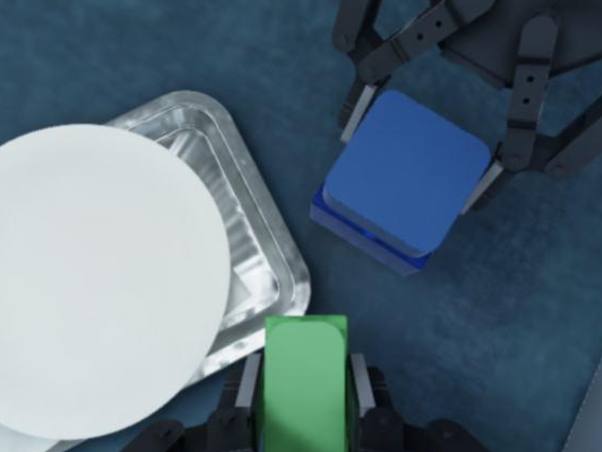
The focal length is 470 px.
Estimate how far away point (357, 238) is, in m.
0.25
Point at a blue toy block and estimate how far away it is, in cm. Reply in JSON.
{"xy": [385, 180], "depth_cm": 21.4}
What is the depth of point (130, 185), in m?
0.33
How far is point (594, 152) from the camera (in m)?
0.20
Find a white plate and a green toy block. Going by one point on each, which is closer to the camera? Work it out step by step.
White plate: at (119, 214), depth ~ 33.2 cm
Green toy block: at (289, 447), depth ~ 15.9 cm
Comparison: 15.9 < 33.2
Answer: green toy block
